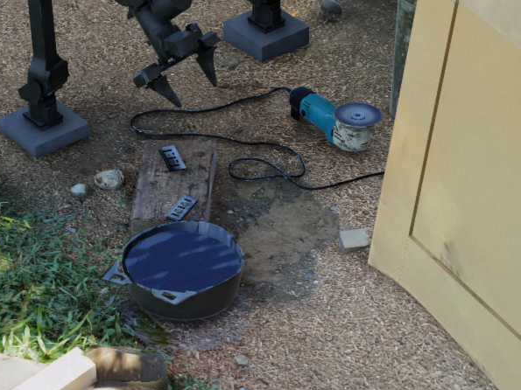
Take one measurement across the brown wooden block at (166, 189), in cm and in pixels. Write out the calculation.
Actual size: about 15.0 cm
Edge pixels: (136, 188), (210, 191)
Apparent size = sqrt((210 - 136)^2 + (191 - 188)^2) = 74 px
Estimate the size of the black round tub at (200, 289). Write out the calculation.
Actual size: about 23.7 cm
Edge pixels: (134, 236), (232, 301)
Apparent size = sqrt((232 - 134)^2 + (301 - 236)^2) = 118 px
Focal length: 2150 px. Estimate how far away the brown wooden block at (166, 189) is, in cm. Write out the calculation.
Depth = focal length * actual size / apparent size = 2150 * 15.0 / 74 = 435.8 cm
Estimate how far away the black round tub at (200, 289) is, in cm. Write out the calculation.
Depth = focal length * actual size / apparent size = 2150 * 23.7 / 118 = 431.8 cm
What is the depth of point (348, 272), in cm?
417.1
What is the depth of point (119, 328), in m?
3.981
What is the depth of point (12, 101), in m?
4.734
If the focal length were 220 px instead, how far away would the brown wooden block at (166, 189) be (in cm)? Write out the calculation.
Depth = focal length * actual size / apparent size = 220 * 15.0 / 74 = 44.6 cm
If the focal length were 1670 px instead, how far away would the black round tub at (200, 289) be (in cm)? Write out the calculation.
Depth = focal length * actual size / apparent size = 1670 * 23.7 / 118 = 335.4 cm
